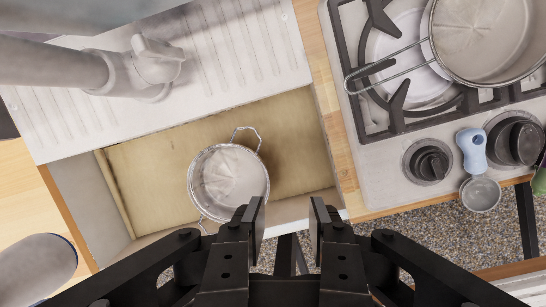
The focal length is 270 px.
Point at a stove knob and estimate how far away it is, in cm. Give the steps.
Position in the image: (425, 162)
Edge pixels: (429, 145), (429, 181)
Size in pixels = 181 - 145 = 36 px
Actual size ≈ 3.5 cm
Depth = focal length · actual size / size in pixels = 270 · 3.5 / 36 = 26.2 cm
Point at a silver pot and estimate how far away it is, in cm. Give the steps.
Position in the image: (234, 175)
Edge pixels: (191, 201), (262, 159)
Size in pixels = √((262 - 191)² + (201 - 159)²) = 82 px
Actual size ≈ 10.2 cm
Depth = focal length · actual size / size in pixels = 270 · 10.2 / 82 = 33.6 cm
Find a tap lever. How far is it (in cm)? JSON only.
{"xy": [147, 56], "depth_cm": 18.0}
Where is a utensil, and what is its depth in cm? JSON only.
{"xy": [474, 140], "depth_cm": 25.5}
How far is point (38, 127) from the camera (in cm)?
28.9
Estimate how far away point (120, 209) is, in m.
0.399
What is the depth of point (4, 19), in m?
0.148
